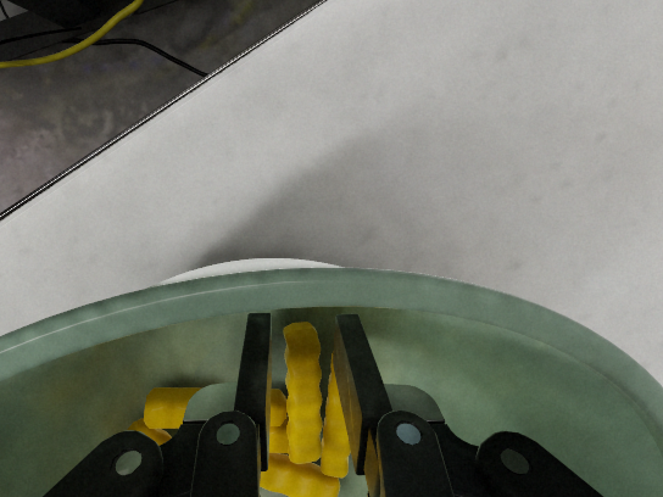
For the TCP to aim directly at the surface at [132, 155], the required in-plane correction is 54 mm to the left and 55 mm up.
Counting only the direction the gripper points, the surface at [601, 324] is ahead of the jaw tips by 37 mm.
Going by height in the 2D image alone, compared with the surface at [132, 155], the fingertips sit lower.
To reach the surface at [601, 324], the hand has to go right.
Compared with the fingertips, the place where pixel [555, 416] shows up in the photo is lower.
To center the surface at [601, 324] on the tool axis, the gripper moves 134 mm to the right and 24 mm down.
